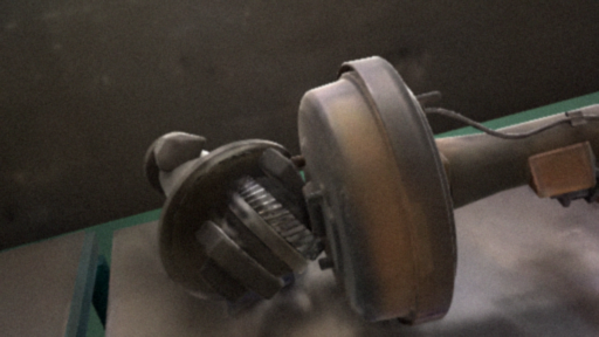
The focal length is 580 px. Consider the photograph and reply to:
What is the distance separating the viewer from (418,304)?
1.684 ft

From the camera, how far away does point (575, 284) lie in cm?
63.6

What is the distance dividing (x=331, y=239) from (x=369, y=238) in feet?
0.251

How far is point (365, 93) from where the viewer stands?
515 mm

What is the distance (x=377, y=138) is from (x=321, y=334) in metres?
0.258

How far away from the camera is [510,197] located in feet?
2.604

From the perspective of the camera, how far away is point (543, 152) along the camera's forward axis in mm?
575

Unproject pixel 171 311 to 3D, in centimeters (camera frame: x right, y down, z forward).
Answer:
(-15.7, 17.6, 70.6)

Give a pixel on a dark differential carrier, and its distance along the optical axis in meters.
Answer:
[234, 231], 0.596 meters

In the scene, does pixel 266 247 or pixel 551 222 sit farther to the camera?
pixel 551 222

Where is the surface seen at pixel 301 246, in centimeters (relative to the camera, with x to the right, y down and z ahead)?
(0.2, 7.9, 58.8)

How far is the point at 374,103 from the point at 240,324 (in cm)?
32.2

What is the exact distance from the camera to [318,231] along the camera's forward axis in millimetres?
575

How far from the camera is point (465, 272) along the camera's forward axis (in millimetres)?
682

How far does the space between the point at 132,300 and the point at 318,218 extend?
0.312m

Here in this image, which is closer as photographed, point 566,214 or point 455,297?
point 455,297

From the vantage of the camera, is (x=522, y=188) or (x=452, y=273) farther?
(x=522, y=188)

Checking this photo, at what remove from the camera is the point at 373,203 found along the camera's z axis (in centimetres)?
47.7
